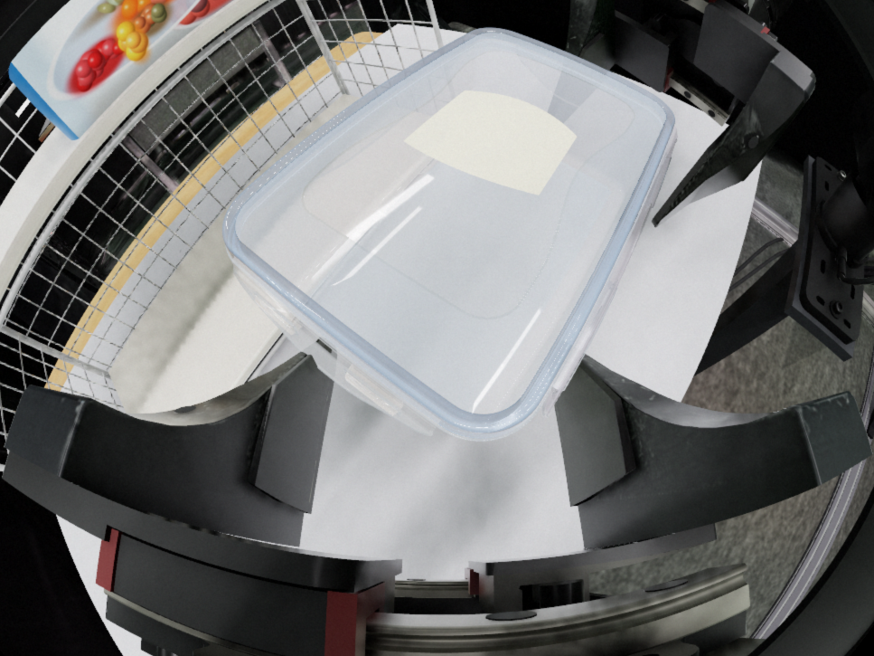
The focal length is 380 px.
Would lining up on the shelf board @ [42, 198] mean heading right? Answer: no
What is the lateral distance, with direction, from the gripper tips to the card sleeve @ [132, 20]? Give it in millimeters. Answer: 126 millimeters left
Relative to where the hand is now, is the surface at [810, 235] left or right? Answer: right
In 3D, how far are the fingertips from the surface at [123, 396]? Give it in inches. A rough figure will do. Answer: roughly 13 inches
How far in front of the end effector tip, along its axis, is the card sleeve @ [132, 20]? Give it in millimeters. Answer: roughly 65 millimeters
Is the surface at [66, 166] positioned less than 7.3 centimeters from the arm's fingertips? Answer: no
